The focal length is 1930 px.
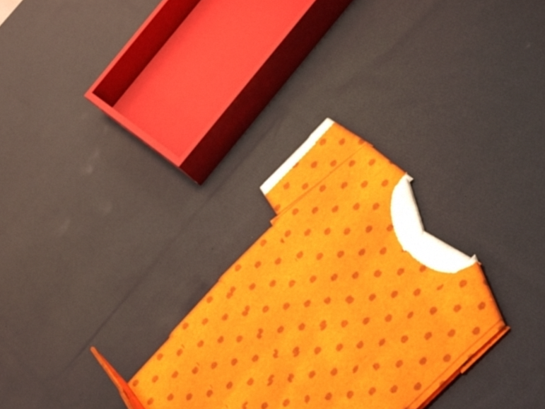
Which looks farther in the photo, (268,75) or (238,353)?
(268,75)

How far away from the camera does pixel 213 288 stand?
194.2cm

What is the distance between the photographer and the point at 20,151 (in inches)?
90.04

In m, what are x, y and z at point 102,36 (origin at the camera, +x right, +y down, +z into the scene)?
(-0.203, -0.201, 2.311)

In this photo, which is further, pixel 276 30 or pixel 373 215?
pixel 276 30

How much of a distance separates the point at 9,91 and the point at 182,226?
1.437 ft

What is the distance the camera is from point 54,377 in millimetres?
2026

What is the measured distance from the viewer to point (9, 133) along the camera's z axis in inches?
91.36

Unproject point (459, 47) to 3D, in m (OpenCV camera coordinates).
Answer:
(0.186, -0.155, 1.921)

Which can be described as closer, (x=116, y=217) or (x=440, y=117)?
(x=440, y=117)

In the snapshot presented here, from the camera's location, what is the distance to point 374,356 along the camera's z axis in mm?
1755

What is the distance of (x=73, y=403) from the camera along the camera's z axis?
6.514 ft

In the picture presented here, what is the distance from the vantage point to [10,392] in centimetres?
205.7

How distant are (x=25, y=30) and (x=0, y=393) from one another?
55.2cm

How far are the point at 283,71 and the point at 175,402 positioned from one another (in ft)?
1.267

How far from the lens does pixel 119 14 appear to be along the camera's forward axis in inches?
91.09

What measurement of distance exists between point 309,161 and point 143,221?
0.729 feet
